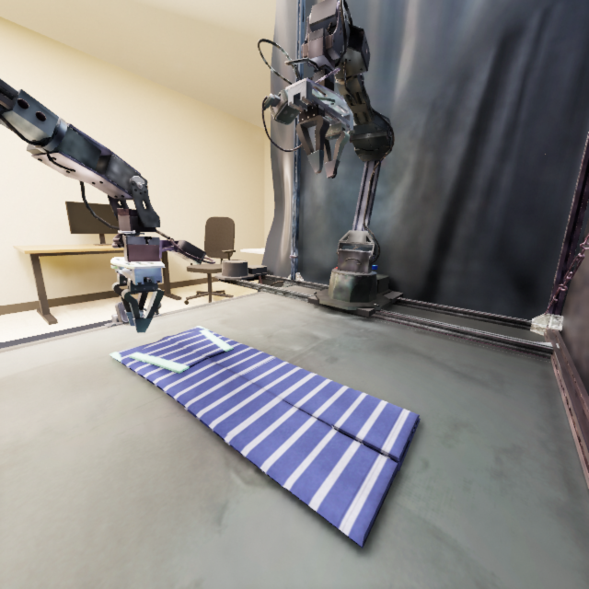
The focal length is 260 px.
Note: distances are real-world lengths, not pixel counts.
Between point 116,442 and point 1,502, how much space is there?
0.08 metres

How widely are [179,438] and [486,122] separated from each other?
33.86 inches

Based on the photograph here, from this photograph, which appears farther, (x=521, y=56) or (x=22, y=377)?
(x=521, y=56)

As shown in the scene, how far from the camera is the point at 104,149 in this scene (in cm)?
34.8

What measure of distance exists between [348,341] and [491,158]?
55.3cm

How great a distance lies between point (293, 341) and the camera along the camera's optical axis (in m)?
0.52

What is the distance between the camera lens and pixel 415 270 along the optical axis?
79.3 centimetres

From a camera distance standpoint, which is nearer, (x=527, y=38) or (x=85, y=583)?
(x=85, y=583)

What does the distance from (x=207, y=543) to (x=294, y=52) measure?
124.1 cm

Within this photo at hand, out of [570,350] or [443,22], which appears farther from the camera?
[443,22]

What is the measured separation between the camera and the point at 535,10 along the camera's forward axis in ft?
1.77

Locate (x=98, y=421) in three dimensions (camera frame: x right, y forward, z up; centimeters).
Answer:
(-21.9, 29.6, -14.2)

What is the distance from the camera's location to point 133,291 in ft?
1.30

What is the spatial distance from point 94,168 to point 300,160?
74.2 centimetres

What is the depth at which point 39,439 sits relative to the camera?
0.27 meters

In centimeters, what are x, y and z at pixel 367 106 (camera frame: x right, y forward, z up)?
(15.8, 57.3, 40.7)

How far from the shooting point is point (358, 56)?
1.482ft

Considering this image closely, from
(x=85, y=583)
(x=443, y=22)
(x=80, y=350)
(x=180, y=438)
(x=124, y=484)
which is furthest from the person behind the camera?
(x=443, y=22)

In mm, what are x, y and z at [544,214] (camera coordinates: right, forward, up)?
(554, 587, 177)

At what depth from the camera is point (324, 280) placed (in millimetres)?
990

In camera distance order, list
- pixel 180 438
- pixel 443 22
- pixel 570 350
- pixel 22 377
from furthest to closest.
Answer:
pixel 443 22 → pixel 570 350 → pixel 22 377 → pixel 180 438

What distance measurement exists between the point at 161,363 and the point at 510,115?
866 mm

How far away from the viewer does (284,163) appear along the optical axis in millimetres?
1052
